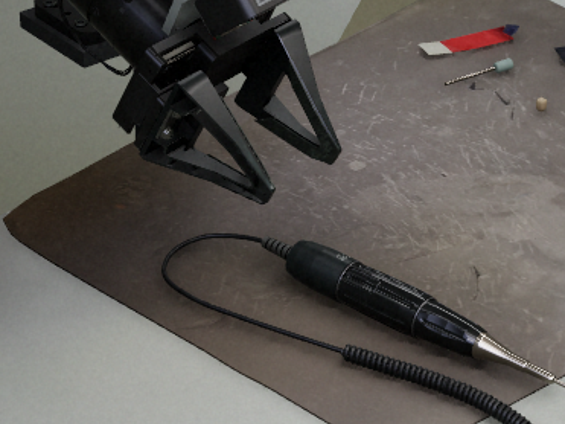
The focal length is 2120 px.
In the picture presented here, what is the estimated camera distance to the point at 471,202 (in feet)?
4.374

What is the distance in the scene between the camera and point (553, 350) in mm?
1198

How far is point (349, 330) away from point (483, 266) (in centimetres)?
10.7

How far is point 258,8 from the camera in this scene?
3.787 ft

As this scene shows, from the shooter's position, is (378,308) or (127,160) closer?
(378,308)

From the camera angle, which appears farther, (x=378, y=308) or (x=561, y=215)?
(x=561, y=215)

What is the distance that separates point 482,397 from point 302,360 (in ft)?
0.352

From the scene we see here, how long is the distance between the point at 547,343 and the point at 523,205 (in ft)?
0.494

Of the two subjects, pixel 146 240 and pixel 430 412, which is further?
pixel 146 240

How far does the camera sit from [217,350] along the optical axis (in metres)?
1.195

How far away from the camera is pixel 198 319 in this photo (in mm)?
1220

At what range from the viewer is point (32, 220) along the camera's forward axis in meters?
1.310

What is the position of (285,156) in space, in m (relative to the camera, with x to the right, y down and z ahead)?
(0.002, -0.036, 1.379)

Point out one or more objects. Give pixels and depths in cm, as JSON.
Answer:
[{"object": "black rotary handpiece", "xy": [354, 289], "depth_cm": 121.3}]

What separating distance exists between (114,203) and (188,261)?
0.081 m

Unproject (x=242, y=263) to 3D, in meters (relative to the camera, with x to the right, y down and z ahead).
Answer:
(-0.024, 0.030, 1.271)

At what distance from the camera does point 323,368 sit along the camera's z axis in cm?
118.1

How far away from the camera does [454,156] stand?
1.382m
